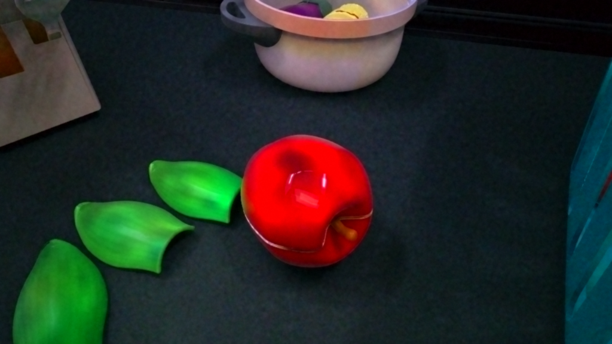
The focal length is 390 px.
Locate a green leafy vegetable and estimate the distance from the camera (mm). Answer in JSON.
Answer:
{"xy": [76, 300], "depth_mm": 151}

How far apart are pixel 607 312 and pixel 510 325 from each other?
0.052 meters

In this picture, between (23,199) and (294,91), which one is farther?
(294,91)

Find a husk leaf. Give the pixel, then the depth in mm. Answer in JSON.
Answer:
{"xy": [124, 230], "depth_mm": 173}

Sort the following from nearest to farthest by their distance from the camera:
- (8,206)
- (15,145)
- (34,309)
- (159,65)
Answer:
(34,309) → (8,206) → (15,145) → (159,65)

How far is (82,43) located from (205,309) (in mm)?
254

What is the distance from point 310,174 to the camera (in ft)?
0.465

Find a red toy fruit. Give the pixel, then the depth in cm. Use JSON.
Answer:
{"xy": [321, 185], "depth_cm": 14.1}

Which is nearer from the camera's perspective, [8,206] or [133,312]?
[133,312]

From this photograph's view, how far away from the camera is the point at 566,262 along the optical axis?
0.172m

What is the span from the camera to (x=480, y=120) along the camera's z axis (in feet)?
0.835

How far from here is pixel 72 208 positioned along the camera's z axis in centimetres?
19.4

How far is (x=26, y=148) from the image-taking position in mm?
223

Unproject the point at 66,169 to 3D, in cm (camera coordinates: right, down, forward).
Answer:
(-13.1, -0.1, 21.2)

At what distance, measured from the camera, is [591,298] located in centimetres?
12.9

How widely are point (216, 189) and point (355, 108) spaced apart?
0.378 ft

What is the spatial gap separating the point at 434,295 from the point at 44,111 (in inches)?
8.93

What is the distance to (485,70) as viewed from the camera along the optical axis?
29.9cm

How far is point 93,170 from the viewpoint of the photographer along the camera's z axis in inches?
8.36

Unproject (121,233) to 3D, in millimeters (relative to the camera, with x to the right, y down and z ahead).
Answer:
(-82, 27, 172)
